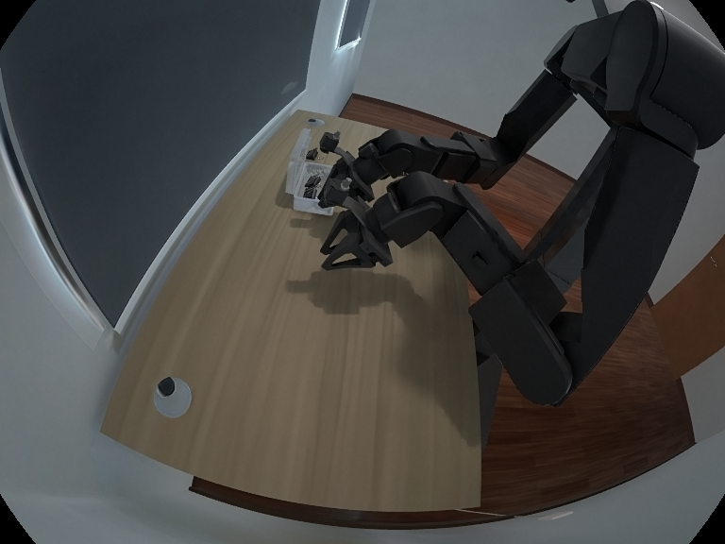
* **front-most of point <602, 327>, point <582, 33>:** point <602, 327>
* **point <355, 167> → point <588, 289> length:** 0.41 meters
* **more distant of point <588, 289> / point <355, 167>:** point <355, 167>
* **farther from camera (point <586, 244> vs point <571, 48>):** point <571, 48>
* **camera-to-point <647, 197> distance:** 0.16 meters
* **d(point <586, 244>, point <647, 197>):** 0.08 meters
